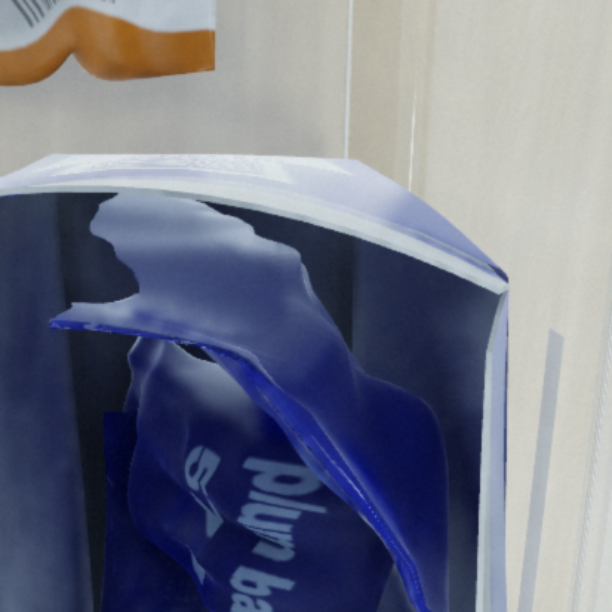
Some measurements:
In this image, which is closer: the spot at pixel (474, 423) or the spot at pixel (381, 516)?
A) the spot at pixel (381, 516)
B) the spot at pixel (474, 423)

A

The packet located at (273, 304) is how far from the camera?
A) 36.0 centimeters
B) 21.1 centimeters
C) 12.4 centimeters

C

Is the separation between the spot at pixel (141, 516) and the camera under 29 centimeters?
A) Yes
B) No

A

How far apart are the spot at pixel (45, 600) and the packet located at (273, 304) in real space, point to point?
A) 0.9 centimeters
B) 3.7 centimeters
C) 7.8 centimeters
D) 1.8 centimeters

C

How far does the spot at pixel (132, 594) lie from the point of view of this shot?
A) 20.6 centimeters
B) 30.3 centimeters

A

